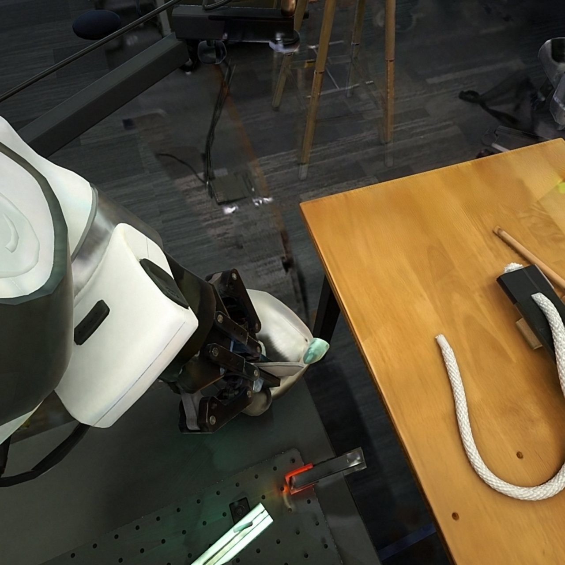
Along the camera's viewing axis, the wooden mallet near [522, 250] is 74.9 cm out.
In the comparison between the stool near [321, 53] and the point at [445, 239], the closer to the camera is the point at [445, 239].
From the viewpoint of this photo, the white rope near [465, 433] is 59.7 cm away.
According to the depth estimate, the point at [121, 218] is 21.1 cm from the camera.
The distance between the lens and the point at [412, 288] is 72.4 cm.
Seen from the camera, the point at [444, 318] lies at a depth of 69.8 cm.
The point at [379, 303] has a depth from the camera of 71.0 cm.
